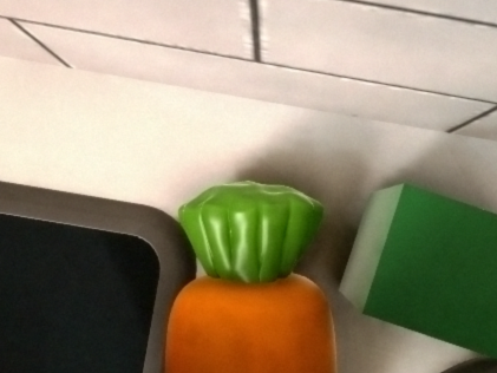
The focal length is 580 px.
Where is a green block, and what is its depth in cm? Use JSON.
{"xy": [418, 243], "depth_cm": 11.1}
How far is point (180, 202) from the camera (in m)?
0.149
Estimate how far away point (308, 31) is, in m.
0.092
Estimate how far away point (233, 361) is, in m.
0.110
